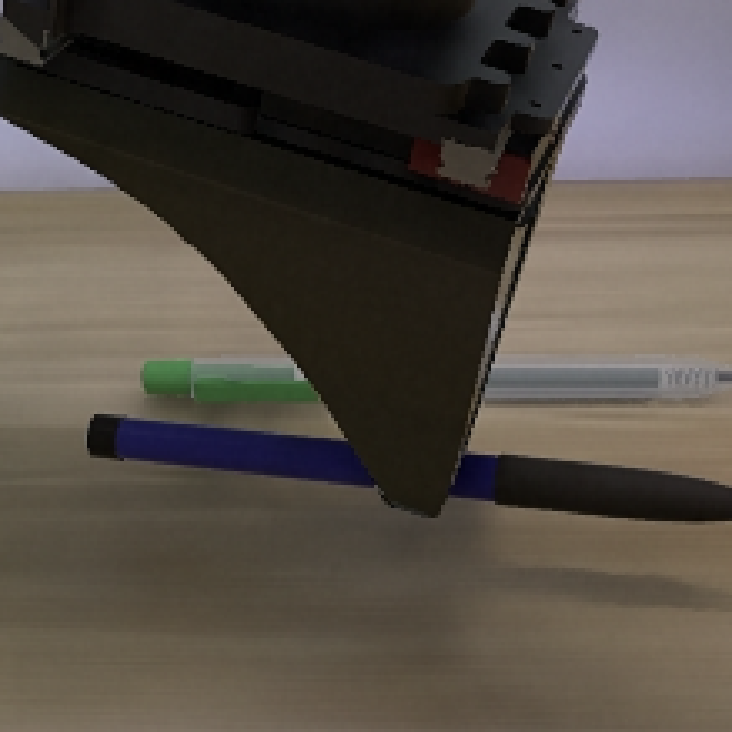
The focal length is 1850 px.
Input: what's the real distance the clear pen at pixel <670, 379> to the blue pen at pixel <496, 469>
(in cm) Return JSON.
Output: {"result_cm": 9.1}
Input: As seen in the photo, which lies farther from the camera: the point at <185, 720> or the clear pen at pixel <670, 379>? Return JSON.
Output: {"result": "clear pen at pixel <670, 379>"}
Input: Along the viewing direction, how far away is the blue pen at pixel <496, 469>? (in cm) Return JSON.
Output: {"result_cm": 37.9}
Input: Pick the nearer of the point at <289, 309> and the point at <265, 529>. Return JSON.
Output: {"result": "point at <289, 309>"}
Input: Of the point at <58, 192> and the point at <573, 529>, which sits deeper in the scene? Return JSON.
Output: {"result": "point at <58, 192>"}
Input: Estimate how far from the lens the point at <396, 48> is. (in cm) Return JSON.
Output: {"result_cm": 31.7}
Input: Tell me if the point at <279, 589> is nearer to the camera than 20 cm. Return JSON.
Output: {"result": false}
